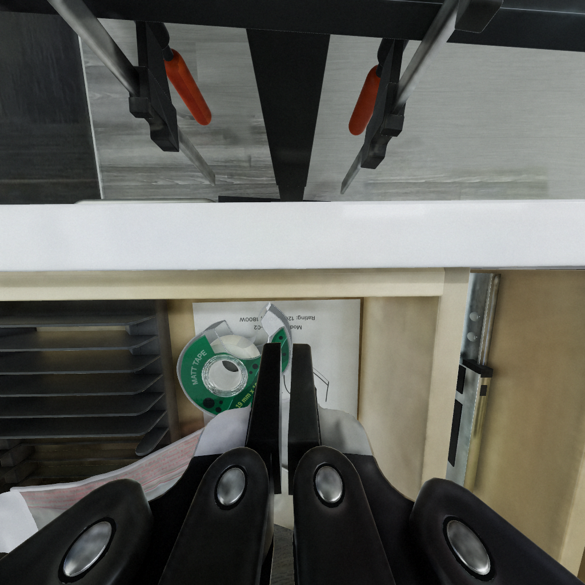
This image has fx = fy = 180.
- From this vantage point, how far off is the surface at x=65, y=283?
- about 0.074 meters
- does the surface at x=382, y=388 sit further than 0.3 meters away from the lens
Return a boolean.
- false
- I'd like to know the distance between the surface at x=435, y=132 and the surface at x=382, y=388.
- about 1.153 meters
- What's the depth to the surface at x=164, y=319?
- about 0.153 meters
